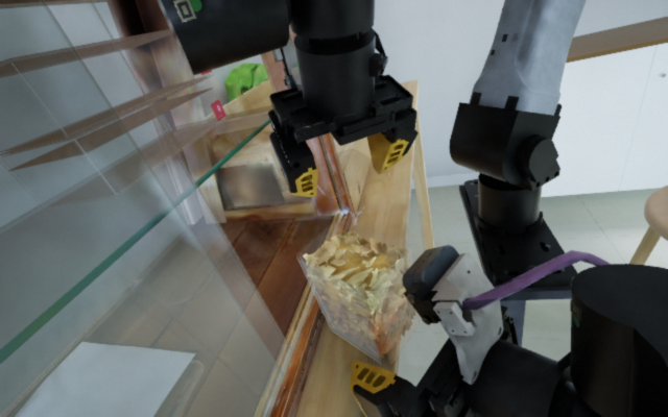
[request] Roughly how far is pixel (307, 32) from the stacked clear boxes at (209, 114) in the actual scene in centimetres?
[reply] approximately 23 cm
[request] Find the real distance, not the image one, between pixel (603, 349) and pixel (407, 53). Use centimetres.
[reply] approximately 204 cm
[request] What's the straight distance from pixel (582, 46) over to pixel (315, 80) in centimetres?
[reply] approximately 185 cm
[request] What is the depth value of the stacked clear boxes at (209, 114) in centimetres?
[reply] approximately 38 cm
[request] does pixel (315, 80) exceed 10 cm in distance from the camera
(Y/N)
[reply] Y
